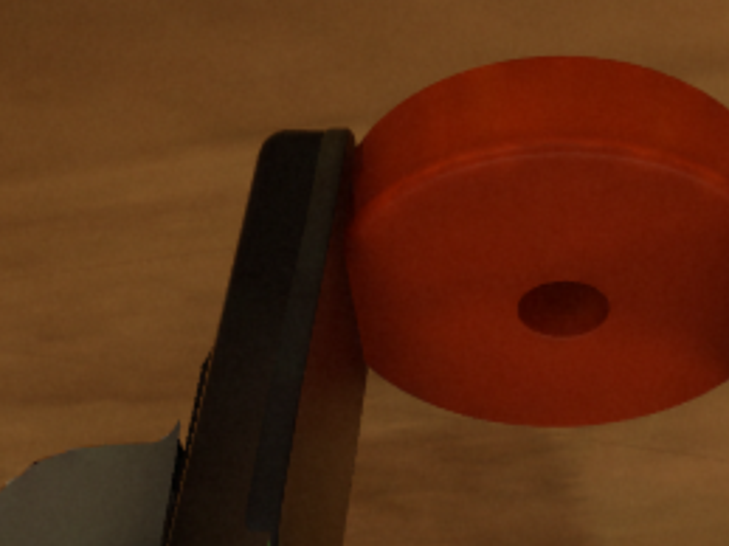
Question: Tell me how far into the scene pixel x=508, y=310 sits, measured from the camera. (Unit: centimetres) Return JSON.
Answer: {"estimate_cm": 9.3}

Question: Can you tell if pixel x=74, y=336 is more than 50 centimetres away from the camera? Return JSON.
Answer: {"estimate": false}

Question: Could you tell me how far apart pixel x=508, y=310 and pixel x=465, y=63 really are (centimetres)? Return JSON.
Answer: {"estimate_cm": 7.6}

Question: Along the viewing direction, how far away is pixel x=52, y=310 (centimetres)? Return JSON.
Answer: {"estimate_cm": 21.7}

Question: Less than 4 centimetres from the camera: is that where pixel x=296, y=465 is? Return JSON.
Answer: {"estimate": false}

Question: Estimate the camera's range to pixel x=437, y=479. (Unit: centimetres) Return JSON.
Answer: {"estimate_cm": 24.9}

